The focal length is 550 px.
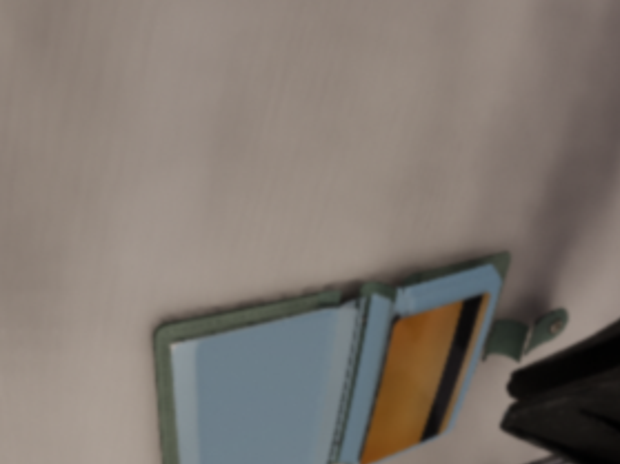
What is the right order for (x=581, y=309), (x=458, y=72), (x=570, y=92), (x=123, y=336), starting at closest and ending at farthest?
(x=123, y=336)
(x=458, y=72)
(x=570, y=92)
(x=581, y=309)

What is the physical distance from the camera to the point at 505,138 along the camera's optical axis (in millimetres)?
216

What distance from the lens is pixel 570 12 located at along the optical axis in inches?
8.15

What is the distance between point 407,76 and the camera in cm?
17.9

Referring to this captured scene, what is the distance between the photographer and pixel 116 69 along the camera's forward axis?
132 millimetres

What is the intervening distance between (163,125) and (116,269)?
0.151 feet

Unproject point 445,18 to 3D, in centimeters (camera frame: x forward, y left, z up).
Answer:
(17.7, -4.9, 7.3)

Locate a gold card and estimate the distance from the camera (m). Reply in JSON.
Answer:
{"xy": [438, 365], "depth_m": 0.232}

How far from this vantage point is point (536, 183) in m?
0.239

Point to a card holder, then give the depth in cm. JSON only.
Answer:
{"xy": [278, 411], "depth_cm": 20.8}

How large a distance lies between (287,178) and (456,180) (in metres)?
0.076

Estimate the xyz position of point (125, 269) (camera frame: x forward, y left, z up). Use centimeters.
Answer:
(15.7, 5.5, -1.1)

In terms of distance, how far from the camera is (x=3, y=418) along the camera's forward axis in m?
0.156

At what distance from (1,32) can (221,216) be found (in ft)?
0.276

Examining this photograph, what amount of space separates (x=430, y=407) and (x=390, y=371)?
46 millimetres

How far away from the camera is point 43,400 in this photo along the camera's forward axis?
0.530 ft

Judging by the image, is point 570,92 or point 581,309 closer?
point 570,92

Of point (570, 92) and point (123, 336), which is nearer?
point (123, 336)

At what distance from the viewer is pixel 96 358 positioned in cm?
16.5
